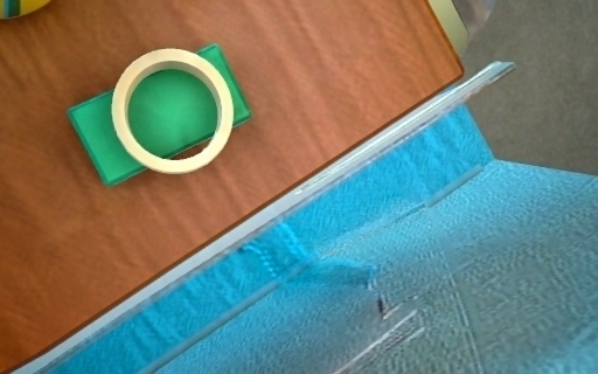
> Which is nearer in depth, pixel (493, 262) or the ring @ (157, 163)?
the ring @ (157, 163)
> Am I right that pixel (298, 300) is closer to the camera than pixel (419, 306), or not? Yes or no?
no
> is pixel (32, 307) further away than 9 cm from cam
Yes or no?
yes
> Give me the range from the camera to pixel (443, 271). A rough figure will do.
42 cm
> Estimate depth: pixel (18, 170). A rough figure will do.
23 cm
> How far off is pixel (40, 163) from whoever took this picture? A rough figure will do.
23 cm
